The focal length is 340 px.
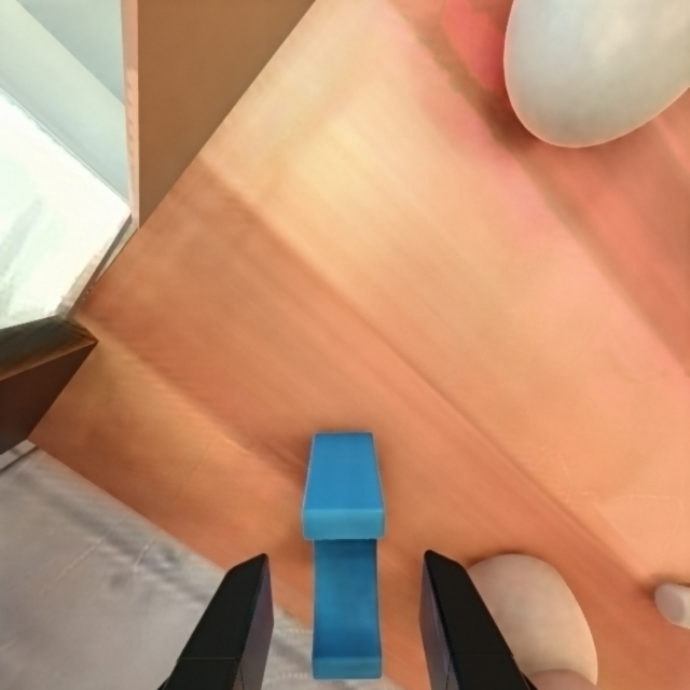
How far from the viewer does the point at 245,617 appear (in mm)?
73

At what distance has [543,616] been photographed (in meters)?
0.11

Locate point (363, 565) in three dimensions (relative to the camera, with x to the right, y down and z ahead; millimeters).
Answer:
(6, 69, 106)

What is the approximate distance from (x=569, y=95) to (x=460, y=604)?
0.10 m

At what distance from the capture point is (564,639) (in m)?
0.10

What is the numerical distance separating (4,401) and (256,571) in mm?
74

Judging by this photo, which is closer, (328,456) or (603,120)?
(603,120)

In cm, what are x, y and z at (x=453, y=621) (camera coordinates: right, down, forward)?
(2.3, 5.8, 7.2)

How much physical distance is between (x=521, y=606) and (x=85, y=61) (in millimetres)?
330

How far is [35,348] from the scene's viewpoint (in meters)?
0.09

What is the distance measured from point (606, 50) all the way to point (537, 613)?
5.77 inches

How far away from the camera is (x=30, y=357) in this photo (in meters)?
0.08

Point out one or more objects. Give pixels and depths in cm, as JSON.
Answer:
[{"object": "blue block", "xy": [347, 613], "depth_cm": 10.3}]

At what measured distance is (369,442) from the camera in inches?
4.24

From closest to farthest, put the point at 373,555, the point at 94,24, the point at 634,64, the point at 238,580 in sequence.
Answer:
1. the point at 634,64
2. the point at 238,580
3. the point at 373,555
4. the point at 94,24

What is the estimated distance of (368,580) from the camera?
4.16 inches

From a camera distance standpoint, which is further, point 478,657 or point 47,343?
point 47,343

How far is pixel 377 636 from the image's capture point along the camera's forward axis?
0.10 meters
